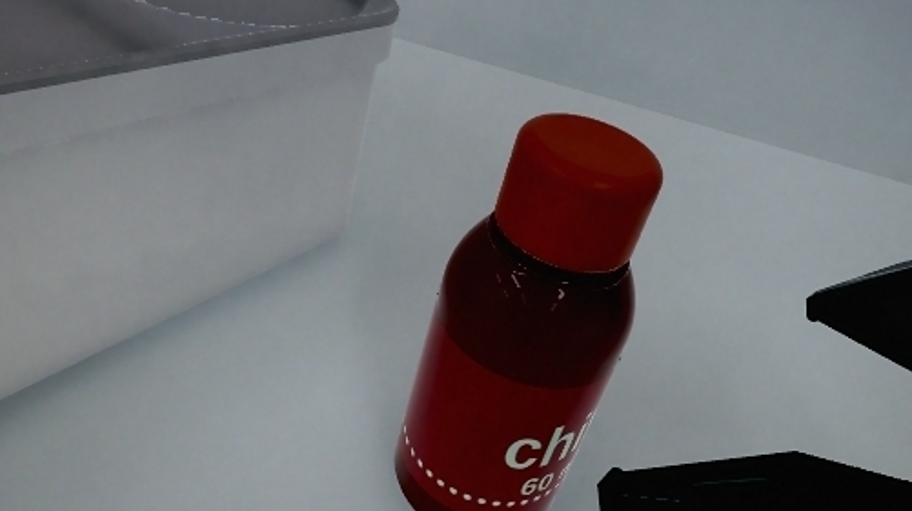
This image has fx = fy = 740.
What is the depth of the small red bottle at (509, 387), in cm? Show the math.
Real size ≈ 4.1 cm
Opposite edges: (420, 353), (591, 418)
Size in the image = sqrt((591 - 420)^2 + (418 - 353)^2) = 183 px
Depth = focal length * real size / size in the image = 740 * 4.1 / 183 = 16.6 cm
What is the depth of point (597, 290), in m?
0.148
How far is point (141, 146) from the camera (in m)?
0.170
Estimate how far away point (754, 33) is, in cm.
46.1
